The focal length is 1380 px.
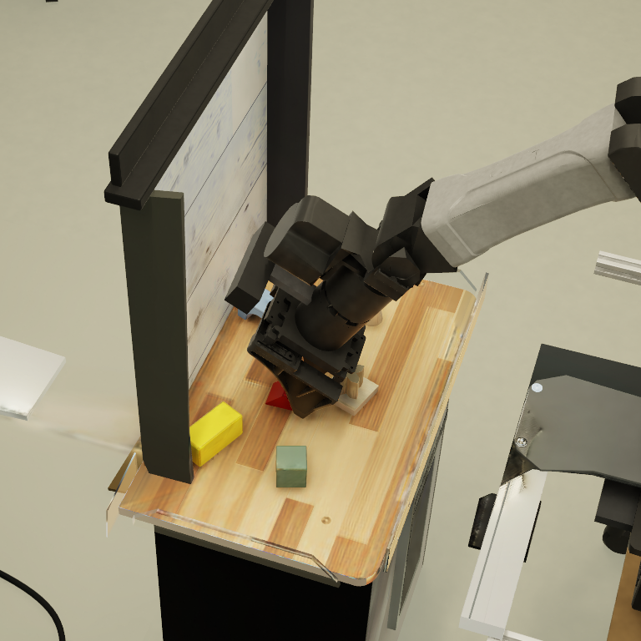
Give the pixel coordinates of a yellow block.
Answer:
(219,423)

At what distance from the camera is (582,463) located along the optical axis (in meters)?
1.326

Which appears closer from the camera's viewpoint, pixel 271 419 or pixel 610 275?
pixel 271 419

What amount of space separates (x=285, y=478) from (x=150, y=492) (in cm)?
13.0

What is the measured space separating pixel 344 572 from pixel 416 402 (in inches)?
8.62

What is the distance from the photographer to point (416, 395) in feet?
4.642

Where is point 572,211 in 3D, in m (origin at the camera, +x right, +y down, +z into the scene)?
(0.204, -0.088, 1.118)

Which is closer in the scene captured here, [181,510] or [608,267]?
[181,510]

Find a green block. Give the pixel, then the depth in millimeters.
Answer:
(290,474), 1312 millimeters

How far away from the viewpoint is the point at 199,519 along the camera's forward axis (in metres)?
1.300

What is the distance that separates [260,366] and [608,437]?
36.0 centimetres

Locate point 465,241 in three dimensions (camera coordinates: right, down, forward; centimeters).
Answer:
(12.1, -6.6, 115.9)

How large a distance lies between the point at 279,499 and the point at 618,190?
453mm

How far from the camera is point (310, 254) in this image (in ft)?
3.996

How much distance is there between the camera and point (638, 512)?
132.6 centimetres

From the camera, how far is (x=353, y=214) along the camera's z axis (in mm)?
1233

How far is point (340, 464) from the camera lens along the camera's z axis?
4.431 feet

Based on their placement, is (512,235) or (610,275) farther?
(610,275)

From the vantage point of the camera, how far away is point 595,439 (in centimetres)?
134.6
